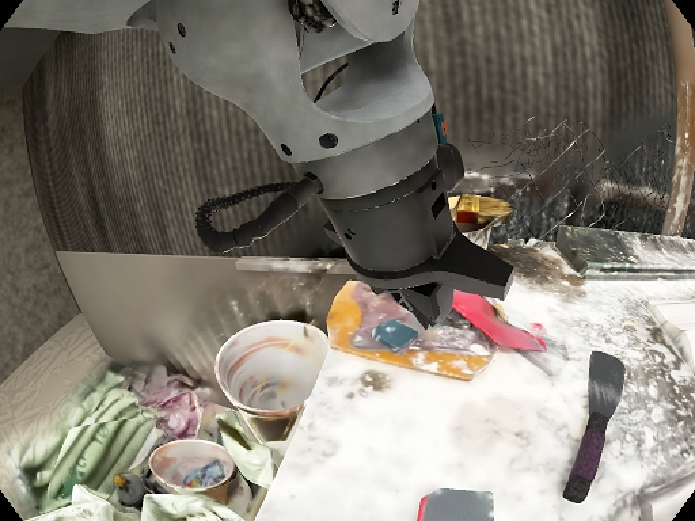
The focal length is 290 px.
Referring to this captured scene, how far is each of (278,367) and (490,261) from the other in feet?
2.20

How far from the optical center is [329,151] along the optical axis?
0.10 metres

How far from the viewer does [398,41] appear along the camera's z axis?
0.11 meters

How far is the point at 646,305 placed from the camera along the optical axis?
0.782ft

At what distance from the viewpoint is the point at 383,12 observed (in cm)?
6.4

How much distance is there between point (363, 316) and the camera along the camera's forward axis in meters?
0.31

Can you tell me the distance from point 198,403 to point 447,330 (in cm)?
105.6

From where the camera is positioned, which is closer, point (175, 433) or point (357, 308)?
point (357, 308)

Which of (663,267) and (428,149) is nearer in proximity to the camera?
(428,149)

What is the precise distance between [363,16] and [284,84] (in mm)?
35

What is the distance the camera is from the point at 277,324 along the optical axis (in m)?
0.65

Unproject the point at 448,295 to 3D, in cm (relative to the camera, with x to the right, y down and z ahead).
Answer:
(7.4, 2.5, 20.1)

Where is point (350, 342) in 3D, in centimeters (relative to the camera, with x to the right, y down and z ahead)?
(0.3, 8.0, 27.1)

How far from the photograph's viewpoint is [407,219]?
0.13 m

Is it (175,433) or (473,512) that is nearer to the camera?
(473,512)

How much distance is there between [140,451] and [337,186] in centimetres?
106.6

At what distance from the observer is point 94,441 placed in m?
0.46
